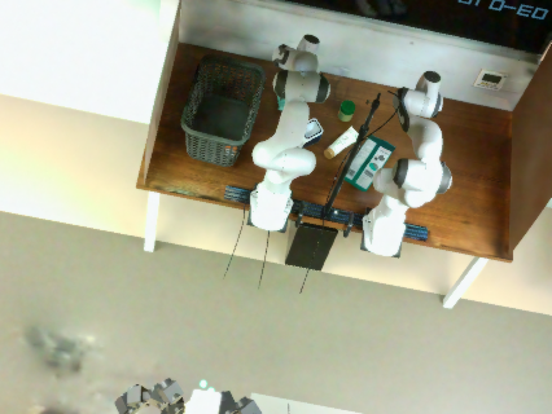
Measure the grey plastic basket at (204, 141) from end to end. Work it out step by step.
Actual size ≈ 47.1 cm
Endpoints: (205, 161), (235, 58)
Apparent size = sqrt((235 - 205)^2 + (161 - 58)^2) = 107 px
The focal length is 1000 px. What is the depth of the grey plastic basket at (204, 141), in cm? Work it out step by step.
Distance = focal length * actual size / apparent size = 1000 * 47.1 / 107 = 440.2 cm
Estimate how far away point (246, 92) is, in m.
4.520
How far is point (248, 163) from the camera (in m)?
4.467
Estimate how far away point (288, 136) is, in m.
3.892
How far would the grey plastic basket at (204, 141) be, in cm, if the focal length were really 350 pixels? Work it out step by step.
Distance = focal length * actual size / apparent size = 350 * 47.1 / 107 = 154.1 cm
